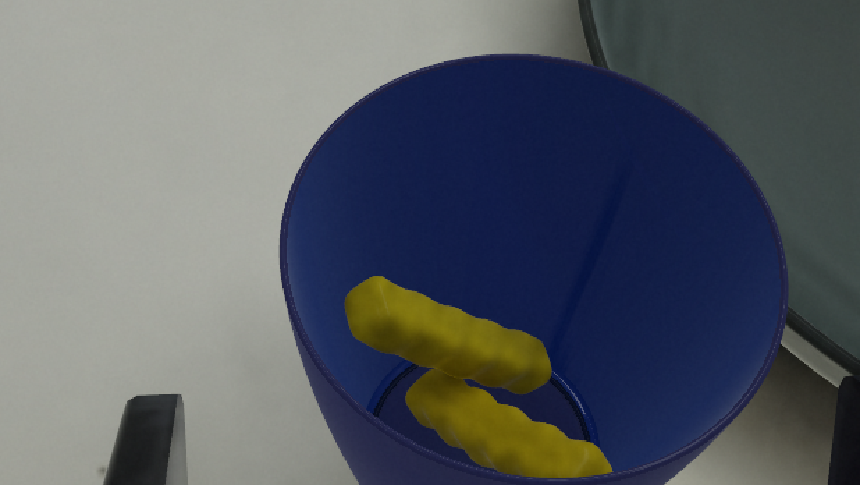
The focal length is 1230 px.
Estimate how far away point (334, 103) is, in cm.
30.8
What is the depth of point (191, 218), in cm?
28.9
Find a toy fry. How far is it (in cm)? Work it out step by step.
Position in the image: (516, 351)
Opposite edges: (435, 369), (459, 308)
Span in the image = √((459 − 435)² + (369 − 308)²) = 66 px
Physical span ≈ 1.3 cm
Distance = focal length × physical span / span in the image = 1230 × 1.3 / 66 = 24.2 cm
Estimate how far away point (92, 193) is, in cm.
29.3
